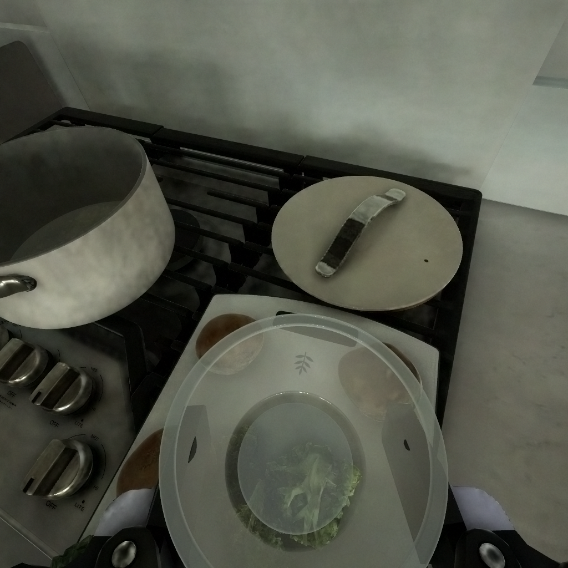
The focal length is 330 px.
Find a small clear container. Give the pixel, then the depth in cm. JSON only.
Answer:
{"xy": [283, 495], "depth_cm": 12.9}

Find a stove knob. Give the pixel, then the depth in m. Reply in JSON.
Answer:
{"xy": [16, 360], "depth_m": 0.309}

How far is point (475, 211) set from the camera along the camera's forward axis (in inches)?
15.31

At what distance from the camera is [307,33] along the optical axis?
410 mm

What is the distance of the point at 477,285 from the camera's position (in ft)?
1.251

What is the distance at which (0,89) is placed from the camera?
1.960 ft

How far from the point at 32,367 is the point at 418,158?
530 mm

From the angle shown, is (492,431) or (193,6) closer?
(492,431)

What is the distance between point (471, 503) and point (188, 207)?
41.8cm

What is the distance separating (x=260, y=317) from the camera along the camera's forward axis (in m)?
0.310

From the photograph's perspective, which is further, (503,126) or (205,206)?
(205,206)

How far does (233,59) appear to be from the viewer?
475 millimetres

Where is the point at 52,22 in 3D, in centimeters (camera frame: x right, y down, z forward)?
(-39.9, -45.2, 56.4)

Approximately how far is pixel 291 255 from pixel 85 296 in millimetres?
192

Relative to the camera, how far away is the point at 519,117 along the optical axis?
1.248 ft

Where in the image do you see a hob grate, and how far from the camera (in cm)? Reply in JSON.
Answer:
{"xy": [232, 148], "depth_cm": 50.7}

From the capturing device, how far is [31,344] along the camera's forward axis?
0.325 meters

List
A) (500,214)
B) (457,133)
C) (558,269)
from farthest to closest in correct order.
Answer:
1. (500,214)
2. (457,133)
3. (558,269)

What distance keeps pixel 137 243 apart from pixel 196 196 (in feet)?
0.911

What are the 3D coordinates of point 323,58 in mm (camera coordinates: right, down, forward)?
(51, -293, 423)
